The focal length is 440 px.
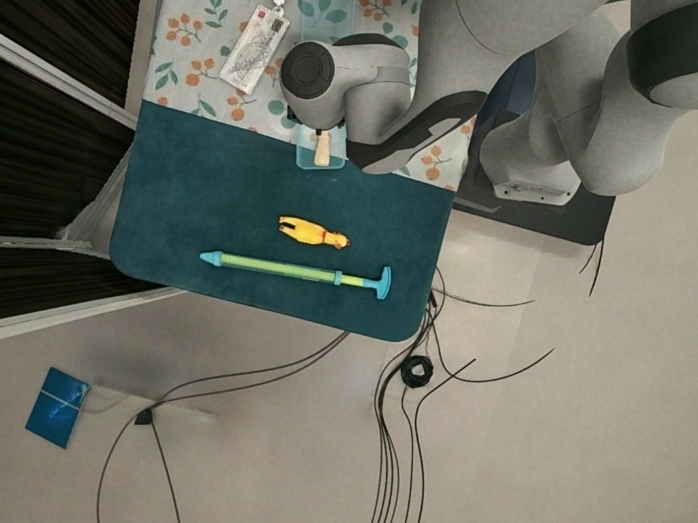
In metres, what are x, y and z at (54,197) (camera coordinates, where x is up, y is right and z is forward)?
(0.197, -0.902, 1.344)

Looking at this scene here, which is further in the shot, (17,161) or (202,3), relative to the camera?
(17,161)

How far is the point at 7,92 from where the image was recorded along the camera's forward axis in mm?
996

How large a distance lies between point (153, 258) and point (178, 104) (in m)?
0.34

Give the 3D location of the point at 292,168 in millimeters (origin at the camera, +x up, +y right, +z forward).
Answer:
(203, -124, 961)

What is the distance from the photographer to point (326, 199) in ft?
3.16

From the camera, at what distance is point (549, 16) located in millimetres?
327

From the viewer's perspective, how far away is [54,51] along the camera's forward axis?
3.579ft

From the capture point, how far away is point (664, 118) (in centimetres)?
48.2

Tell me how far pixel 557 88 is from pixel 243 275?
692 mm

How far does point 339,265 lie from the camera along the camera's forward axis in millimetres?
966

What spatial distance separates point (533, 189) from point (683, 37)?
0.68m

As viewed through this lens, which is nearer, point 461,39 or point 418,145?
point 461,39

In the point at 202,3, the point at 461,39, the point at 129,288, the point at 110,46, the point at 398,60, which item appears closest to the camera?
the point at 461,39

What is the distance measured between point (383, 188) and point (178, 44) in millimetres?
543

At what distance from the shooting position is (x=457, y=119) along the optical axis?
47.5 centimetres

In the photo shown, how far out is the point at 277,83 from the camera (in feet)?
3.13
